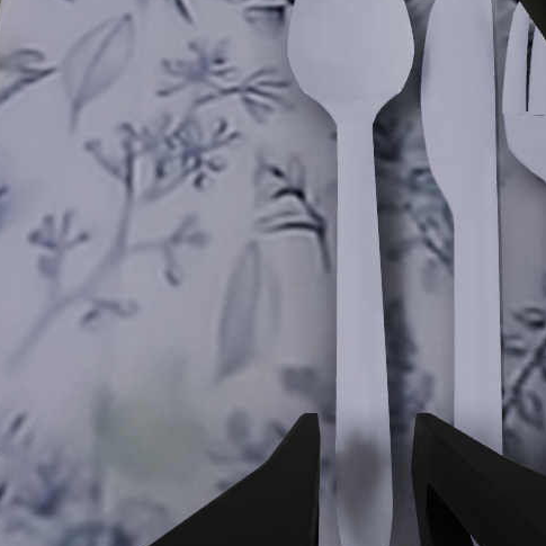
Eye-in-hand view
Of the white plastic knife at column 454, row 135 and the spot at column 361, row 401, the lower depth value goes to the spot at column 361, row 401.
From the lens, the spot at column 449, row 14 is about 0.18 m away.
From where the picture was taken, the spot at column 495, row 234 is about 0.16 m away.
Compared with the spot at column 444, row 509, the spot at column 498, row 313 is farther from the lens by 0.04 m.
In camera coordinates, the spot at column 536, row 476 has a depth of 0.08 m.
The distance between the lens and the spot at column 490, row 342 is 0.15 m.
